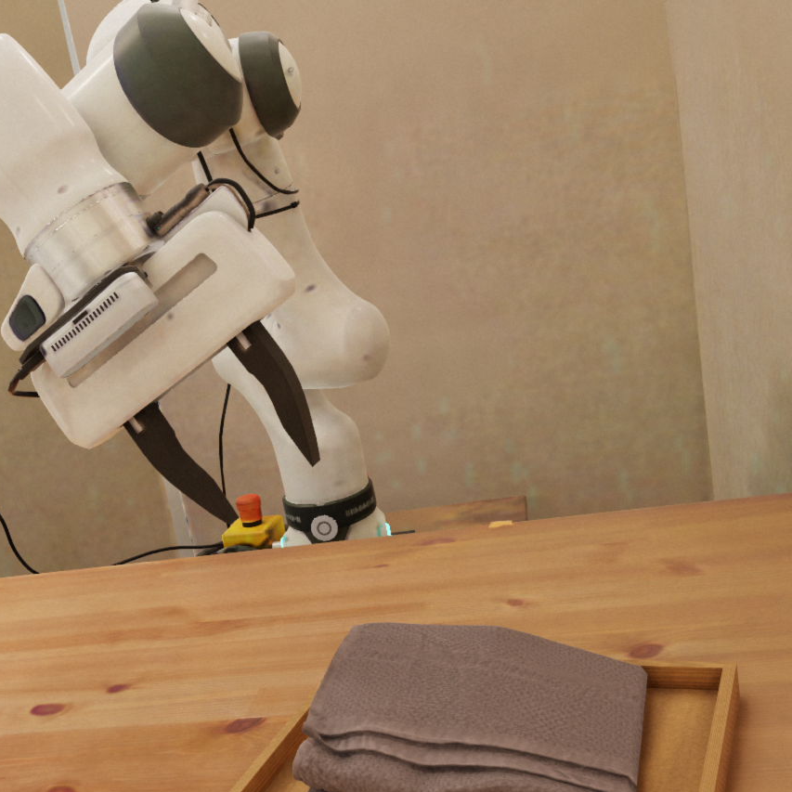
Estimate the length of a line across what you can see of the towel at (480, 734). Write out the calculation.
Real span ~ 20.5 cm
Opposite edges: (302, 726), (641, 742)
Apparent span = sqrt((641 - 302)**2 + (742 - 726)**2) = 339 px
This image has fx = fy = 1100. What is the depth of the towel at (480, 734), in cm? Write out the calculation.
Depth = focal length * real span / apparent span = 1100 * 20.5 / 339 = 66.5 cm
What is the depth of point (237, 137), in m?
1.158
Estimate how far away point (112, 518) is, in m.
1.933
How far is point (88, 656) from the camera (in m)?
1.017
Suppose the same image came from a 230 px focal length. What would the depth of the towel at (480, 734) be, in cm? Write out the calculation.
Depth = focal length * real span / apparent span = 230 * 20.5 / 339 = 13.9 cm
